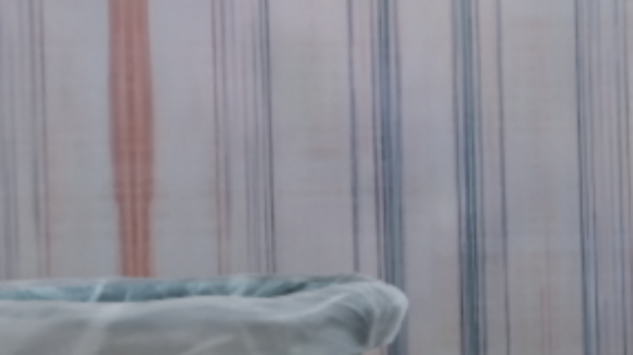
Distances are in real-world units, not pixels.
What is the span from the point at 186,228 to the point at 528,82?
33.6 cm

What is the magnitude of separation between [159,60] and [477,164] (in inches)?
11.69

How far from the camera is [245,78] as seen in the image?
3.544 feet

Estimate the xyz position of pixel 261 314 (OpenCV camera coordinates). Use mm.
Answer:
(-25, 63, 566)

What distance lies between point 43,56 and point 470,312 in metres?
0.436

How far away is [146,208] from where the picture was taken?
1.057m

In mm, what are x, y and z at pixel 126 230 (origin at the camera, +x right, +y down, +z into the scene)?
(-162, 45, 1052)

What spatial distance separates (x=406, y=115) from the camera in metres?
1.109

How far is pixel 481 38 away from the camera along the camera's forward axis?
112.7 cm

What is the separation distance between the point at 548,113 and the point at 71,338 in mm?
679

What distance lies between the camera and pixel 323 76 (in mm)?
1095

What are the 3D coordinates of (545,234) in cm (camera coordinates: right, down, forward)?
(20.7, 5.2, 113.1)

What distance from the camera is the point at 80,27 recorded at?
1.052 m

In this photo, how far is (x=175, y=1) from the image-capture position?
1.070 m

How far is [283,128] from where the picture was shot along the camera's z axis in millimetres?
1085

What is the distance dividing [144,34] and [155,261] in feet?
0.637

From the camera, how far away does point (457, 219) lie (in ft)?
3.656
